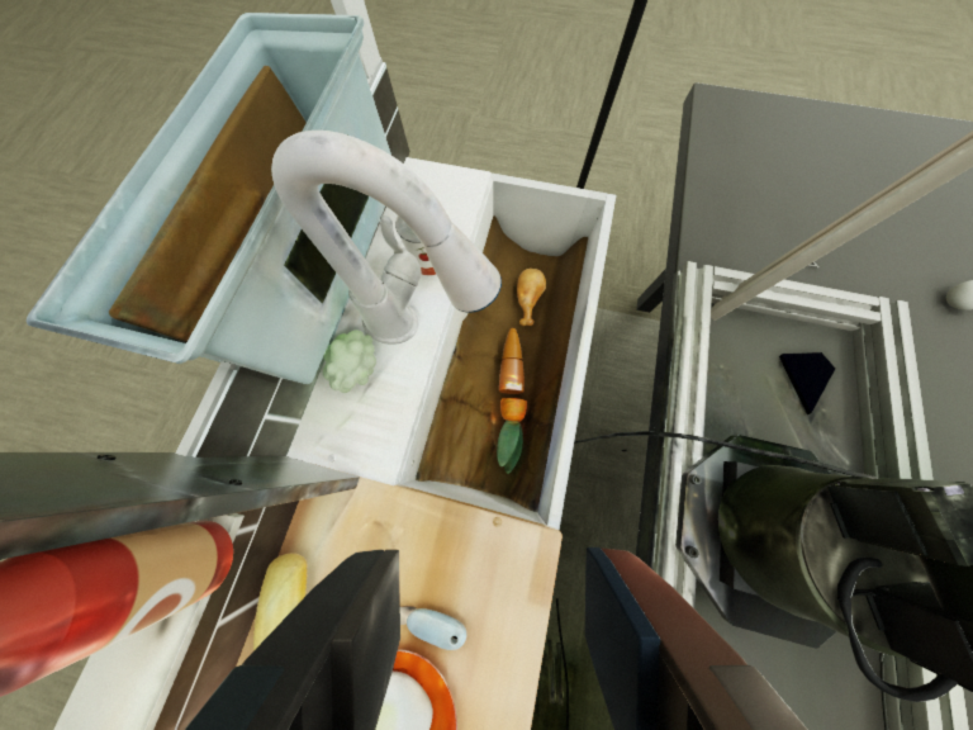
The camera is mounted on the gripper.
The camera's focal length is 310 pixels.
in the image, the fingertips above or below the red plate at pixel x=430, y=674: above
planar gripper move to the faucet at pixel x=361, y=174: 5 centimetres to the left, then 14 centimetres up
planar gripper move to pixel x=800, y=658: 27 centimetres to the right, then 20 centimetres down
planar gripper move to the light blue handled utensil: 5 centimetres to the left, then 16 centimetres down
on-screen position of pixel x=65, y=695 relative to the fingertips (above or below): below
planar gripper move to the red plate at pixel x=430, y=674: 5 centimetres to the left, then 19 centimetres down
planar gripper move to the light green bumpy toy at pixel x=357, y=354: 12 centimetres to the left, then 6 centimetres up
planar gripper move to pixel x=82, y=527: 14 centimetres to the left, then 0 centimetres up
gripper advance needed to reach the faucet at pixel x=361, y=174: 5 centimetres
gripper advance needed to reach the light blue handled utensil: 16 centimetres
